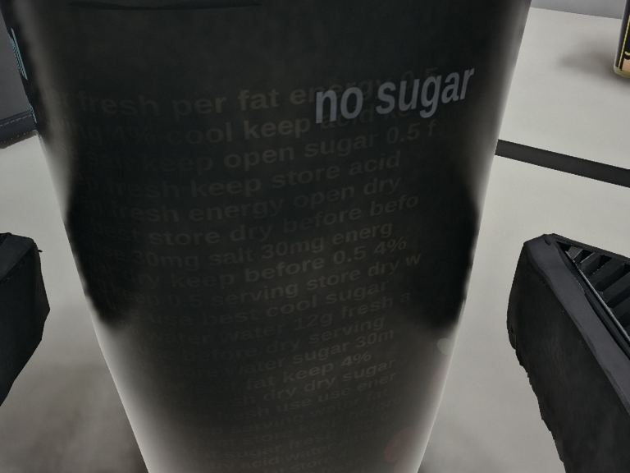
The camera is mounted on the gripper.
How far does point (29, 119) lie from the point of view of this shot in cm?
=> It's 29.7 centimeters away.
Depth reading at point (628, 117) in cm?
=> 32.9 centimeters.
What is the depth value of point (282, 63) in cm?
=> 6.0 centimeters from the camera.
